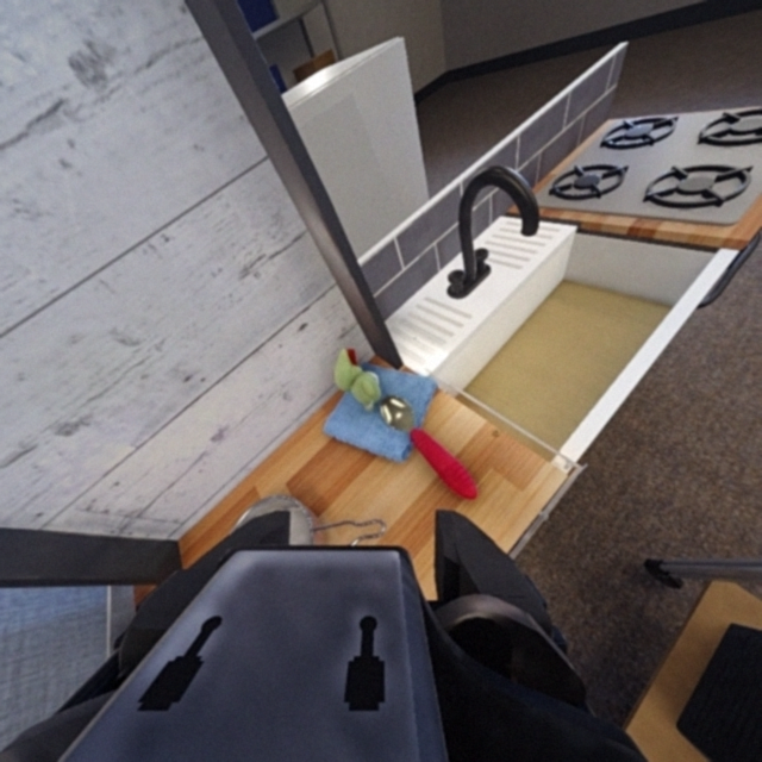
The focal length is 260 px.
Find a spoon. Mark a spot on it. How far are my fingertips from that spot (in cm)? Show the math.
Where the fingertips would meet: at (363, 532), depth ≈ 10.3 cm
Spoon: at (460, 481), depth ≈ 22.8 cm
Forward = object depth - fingertip depth = 22.8 - 10.3 = 12.5 cm
Right of the fingertips ≈ 7.7 cm
Down from the fingertips ≈ 2.8 cm
Total distance = √(forward² + right² + down²) = √(12.5² + 7.7² + 2.8²) = 14.9 cm
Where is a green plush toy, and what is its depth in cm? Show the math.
Location: (345, 364)
Opposite edges: (338, 358), (375, 403)
Size in the image = √((375 - 338)² + (403 - 358)²) = 58 px
Real size ≈ 6.5 cm
Distance = focal length × real size / size in the image = 260 × 6.5 / 58 = 29.1 cm
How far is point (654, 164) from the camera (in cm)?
38.3
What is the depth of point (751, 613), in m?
0.361
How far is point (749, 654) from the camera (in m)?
0.311
